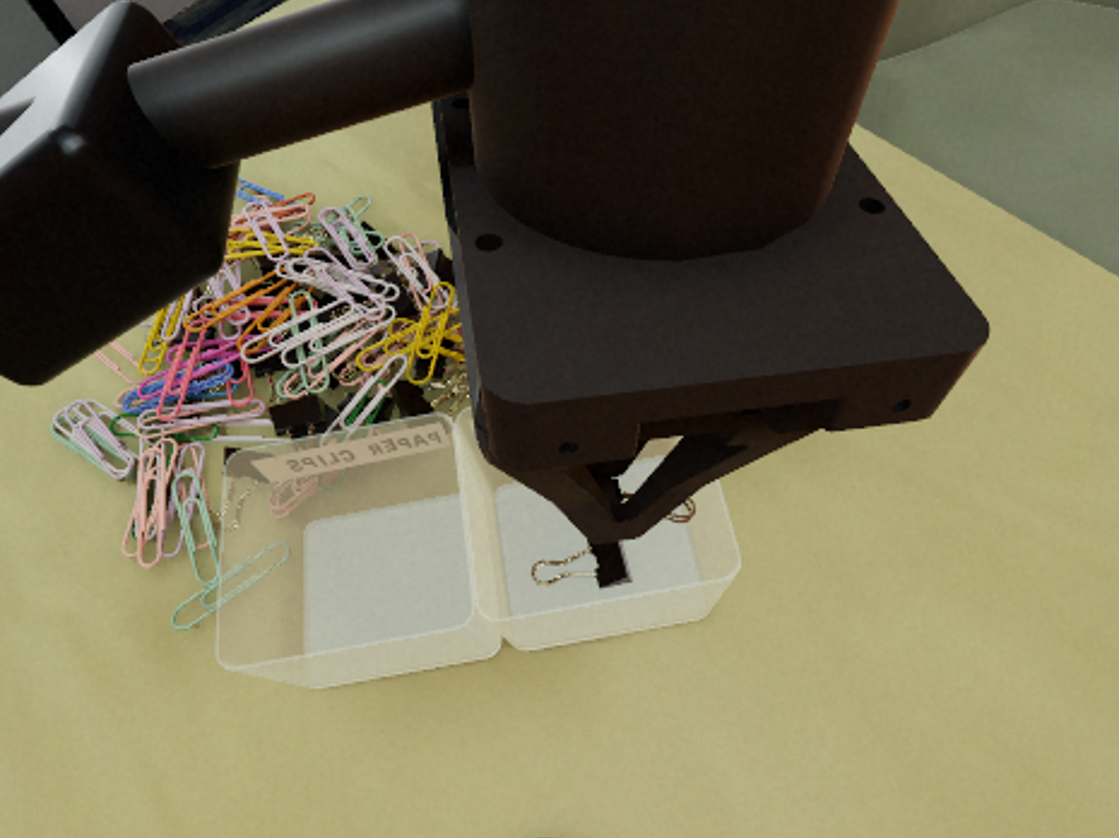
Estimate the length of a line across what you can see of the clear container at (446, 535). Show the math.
Physical span ≈ 8.0 cm
Opposite edges: (443, 414), (487, 657)
Apparent span = √((487 − 443)² + (657 − 414)²) = 247 px
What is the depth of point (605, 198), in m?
0.086
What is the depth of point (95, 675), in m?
0.245
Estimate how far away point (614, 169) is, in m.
0.083
